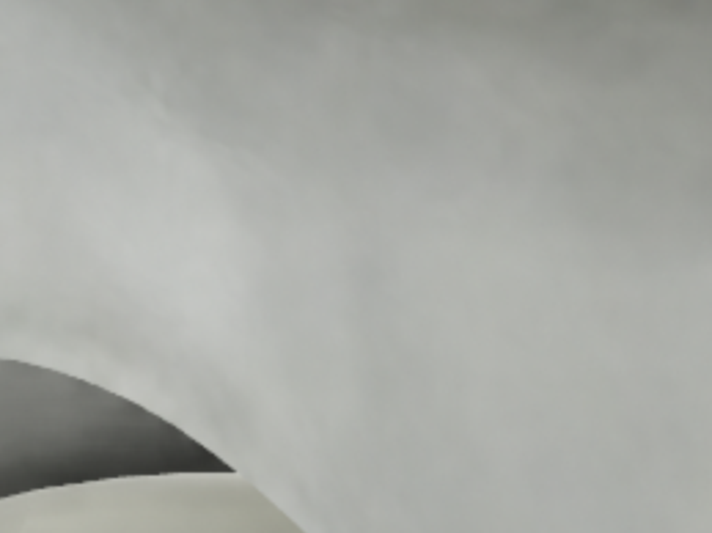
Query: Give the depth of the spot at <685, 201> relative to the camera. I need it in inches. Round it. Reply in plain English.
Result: The distance between the lens and the spot at <685, 201> is 3 in.
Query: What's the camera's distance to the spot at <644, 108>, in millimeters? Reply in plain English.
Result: The distance between the lens and the spot at <644, 108> is 80 mm.
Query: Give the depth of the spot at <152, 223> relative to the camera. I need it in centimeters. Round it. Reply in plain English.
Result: The spot at <152, 223> appears at a camera distance of 10 cm.
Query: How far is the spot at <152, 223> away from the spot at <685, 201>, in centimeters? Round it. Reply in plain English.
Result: The direct distance between the spot at <152, 223> and the spot at <685, 201> works out to 3 cm.
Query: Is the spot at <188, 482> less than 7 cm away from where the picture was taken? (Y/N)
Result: N
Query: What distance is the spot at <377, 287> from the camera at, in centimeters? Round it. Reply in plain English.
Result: Relative to the camera, the spot at <377, 287> sits at a depth of 9 cm.
